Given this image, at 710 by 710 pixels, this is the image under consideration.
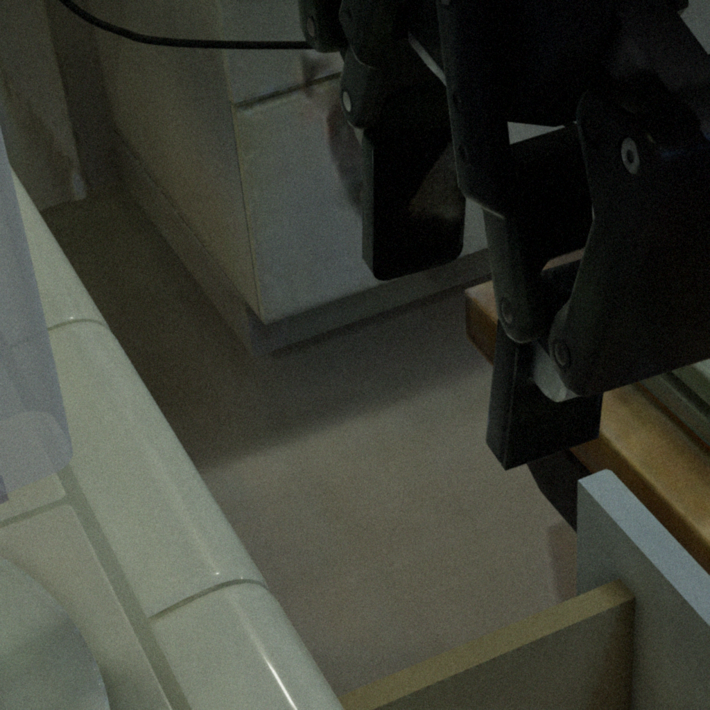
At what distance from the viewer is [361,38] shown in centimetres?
28.8

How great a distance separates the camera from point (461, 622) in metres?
1.697

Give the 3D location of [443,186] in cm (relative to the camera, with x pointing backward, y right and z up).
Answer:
(-33.3, 1.9, 3.6)

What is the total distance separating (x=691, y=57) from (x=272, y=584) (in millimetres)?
1577

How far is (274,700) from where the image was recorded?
438mm

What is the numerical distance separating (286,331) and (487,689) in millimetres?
1537

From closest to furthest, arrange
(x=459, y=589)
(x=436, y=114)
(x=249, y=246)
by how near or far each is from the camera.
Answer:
1. (x=436, y=114)
2. (x=459, y=589)
3. (x=249, y=246)

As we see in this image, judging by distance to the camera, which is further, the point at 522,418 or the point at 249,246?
the point at 249,246

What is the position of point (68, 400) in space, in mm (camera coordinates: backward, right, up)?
(-553, -101, -16)

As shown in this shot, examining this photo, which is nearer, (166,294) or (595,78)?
(595,78)

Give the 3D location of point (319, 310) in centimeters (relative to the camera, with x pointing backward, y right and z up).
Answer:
(-210.5, -4.8, 6.0)

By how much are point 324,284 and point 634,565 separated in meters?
1.431

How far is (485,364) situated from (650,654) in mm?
1462

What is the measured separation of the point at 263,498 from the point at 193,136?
0.479 meters

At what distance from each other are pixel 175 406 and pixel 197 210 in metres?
0.275

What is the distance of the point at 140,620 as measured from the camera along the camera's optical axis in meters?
0.469

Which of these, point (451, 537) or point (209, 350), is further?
point (209, 350)

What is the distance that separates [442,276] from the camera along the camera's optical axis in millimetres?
2170

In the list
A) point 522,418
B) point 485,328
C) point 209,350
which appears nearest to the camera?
point 522,418

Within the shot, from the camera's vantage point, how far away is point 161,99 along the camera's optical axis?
2098 mm

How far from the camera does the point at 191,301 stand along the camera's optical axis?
221.0 cm

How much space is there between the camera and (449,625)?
1696 millimetres

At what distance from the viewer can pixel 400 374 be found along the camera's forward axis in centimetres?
204.4
